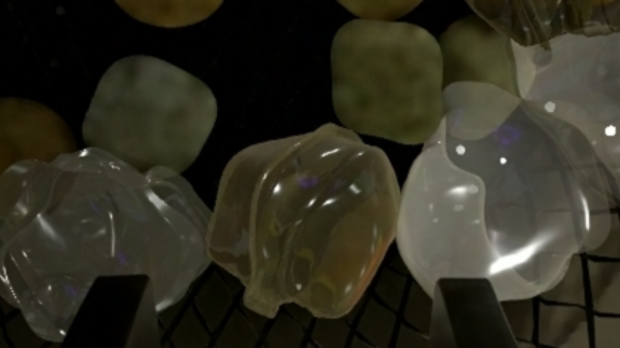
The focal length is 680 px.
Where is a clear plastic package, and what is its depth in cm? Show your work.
Pixel: (313, 242)
Endpoints: (211, 220), (397, 220)
Size in the image = 397 - 211 = 186 px
Real size: about 3.5 cm
Depth = focal length * real size / size in the image = 680 * 3.5 / 186 = 12.8 cm
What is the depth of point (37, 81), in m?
0.139
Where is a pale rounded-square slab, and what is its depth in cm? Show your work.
Pixel: (132, 121)
Endpoints: (96, 88), (205, 143)
Size in the image = sqrt((205 - 96)^2 + (143 - 88)^2) = 122 px
Real size: about 2.3 cm
Depth = focal length * real size / size in the image = 680 * 2.3 / 122 = 12.8 cm
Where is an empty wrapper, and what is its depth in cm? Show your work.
Pixel: (502, 173)
Endpoints: (497, 87), (562, 279)
Size in the image = sqrt((562 - 497)^2 + (279 - 87)^2) = 203 px
Real size: about 3.9 cm
Depth = focal length * real size / size in the image = 680 * 3.9 / 203 = 13.1 cm
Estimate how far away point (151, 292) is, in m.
0.090
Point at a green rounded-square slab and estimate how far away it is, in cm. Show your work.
Pixel: (371, 53)
Endpoints: (386, 21), (386, 138)
Size in the image = 138 - 21 = 117 px
Real size: about 2.3 cm
Depth = focal length * real size / size in the image = 680 * 2.3 / 117 = 13.4 cm
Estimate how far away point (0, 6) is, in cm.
13.2
